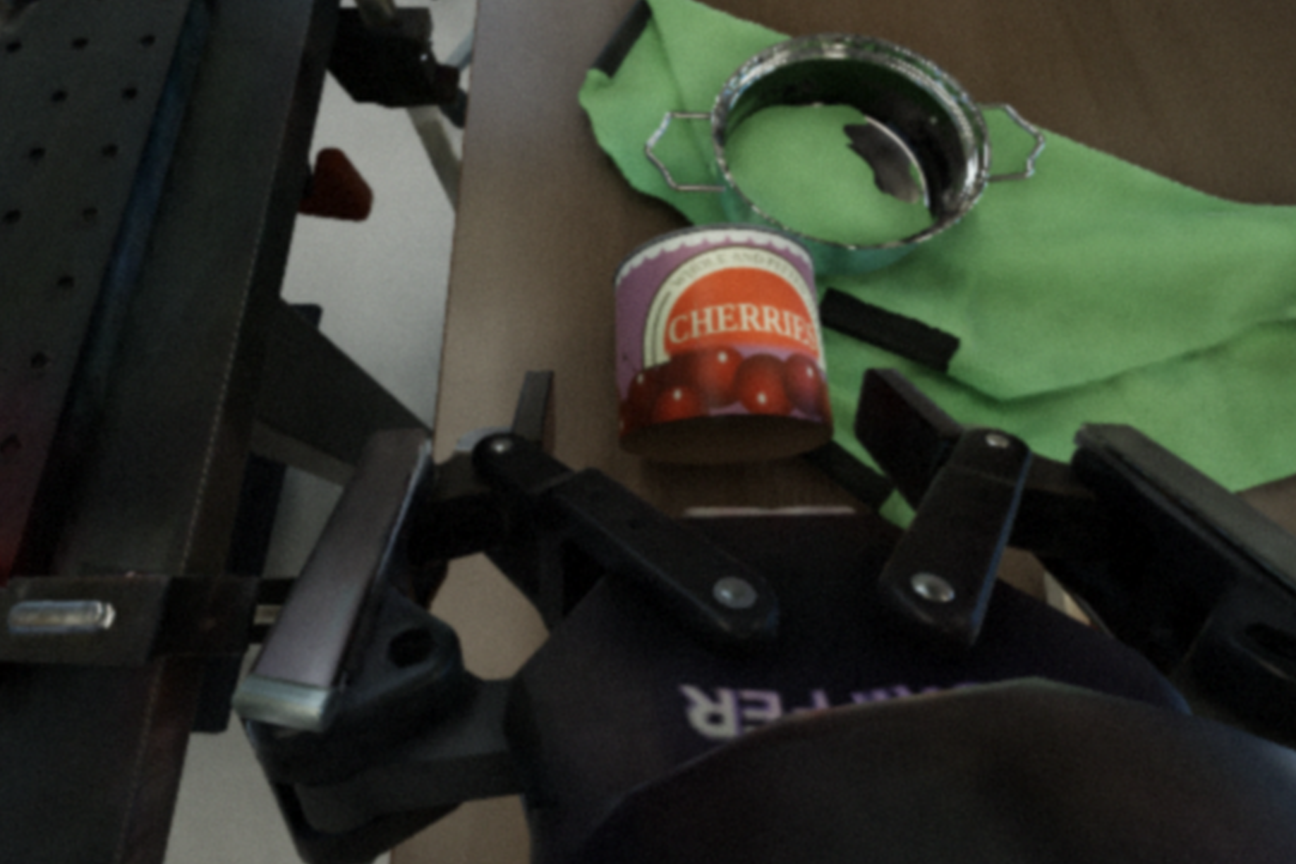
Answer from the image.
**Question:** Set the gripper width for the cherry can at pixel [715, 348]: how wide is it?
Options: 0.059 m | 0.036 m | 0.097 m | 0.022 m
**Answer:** 0.059 m

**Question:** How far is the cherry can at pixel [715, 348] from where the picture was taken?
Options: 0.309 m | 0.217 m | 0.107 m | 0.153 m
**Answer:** 0.153 m

